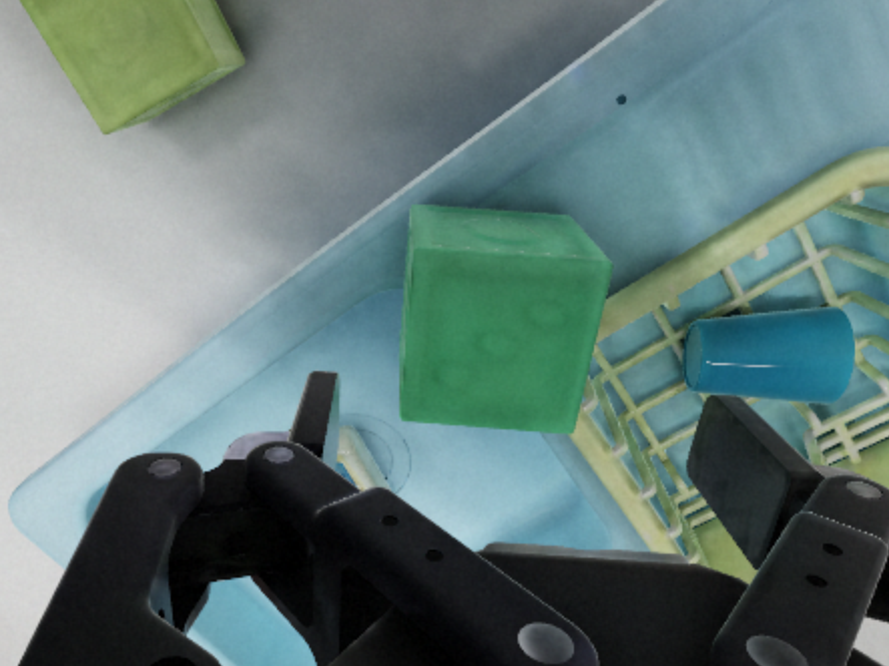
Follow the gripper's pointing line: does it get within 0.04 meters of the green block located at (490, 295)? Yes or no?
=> yes
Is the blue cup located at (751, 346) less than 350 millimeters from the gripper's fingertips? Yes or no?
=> yes
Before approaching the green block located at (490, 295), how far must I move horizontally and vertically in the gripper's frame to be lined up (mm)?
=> The gripper should go 3 millimeters to the left and 17 millimeters up.
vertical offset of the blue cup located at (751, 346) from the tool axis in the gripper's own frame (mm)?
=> The TCP, moving up or down in the gripper frame to center on the blue cup located at (751, 346), needs to go 26 millimeters down.
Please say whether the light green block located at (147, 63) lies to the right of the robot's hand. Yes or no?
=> no
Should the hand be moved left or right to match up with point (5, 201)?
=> Left, that's it.
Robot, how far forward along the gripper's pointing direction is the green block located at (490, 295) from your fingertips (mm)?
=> About 29 millimeters.
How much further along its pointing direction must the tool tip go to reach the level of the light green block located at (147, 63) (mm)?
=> I'd say 127 millimeters.
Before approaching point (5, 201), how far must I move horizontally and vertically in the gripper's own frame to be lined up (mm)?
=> The in-plane displacement from the gripper axis to point (5, 201) amounts to 223 millimeters to the left and 13 millimeters up.
